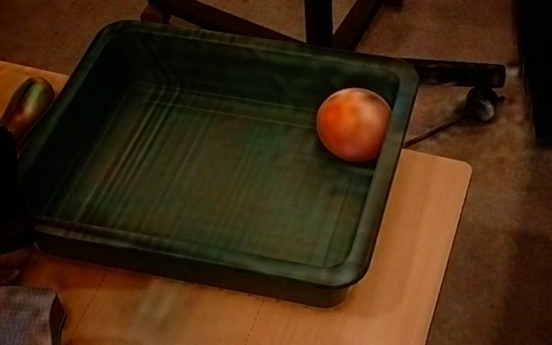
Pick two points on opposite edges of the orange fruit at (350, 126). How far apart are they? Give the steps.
Real size ≈ 7.0 cm
Opposite edges: (341, 158), (362, 88)
Size in pixels = sqrt((362 - 341)^2 + (158 - 88)^2) = 73 px
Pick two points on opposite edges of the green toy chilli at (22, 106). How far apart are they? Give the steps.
Real size ≈ 3.7 cm
Opposite edges: (11, 97), (39, 120)
Size in pixels = sqrt((39 - 11)^2 + (120 - 97)^2) = 36 px
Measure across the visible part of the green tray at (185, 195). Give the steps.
Real size ≈ 34.0 cm
Opposite edges: (41, 121), (390, 189)
Size in pixels = sqrt((390 - 41)^2 + (189 - 121)^2) = 356 px
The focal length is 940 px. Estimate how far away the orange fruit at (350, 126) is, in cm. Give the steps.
Distance from the camera = focal length * real size / size in pixels = 940 * 7.0 / 73 = 90.1 cm
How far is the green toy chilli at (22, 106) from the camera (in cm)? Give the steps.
Distance from the camera = focal length * real size / size in pixels = 940 * 3.7 / 36 = 96.6 cm
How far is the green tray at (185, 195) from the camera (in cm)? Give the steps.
Distance from the camera = focal length * real size / size in pixels = 940 * 34.0 / 356 = 89.8 cm
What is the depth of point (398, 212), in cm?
89.1
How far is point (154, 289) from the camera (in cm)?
85.0
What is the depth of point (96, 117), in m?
0.97
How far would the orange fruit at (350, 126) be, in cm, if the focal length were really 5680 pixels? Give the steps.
Distance from the camera = focal length * real size / size in pixels = 5680 * 7.0 / 73 = 544.7 cm
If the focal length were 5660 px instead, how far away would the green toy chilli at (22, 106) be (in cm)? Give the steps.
Distance from the camera = focal length * real size / size in pixels = 5660 * 3.7 / 36 = 581.7 cm
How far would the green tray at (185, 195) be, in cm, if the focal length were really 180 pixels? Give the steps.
Distance from the camera = focal length * real size / size in pixels = 180 * 34.0 / 356 = 17.2 cm
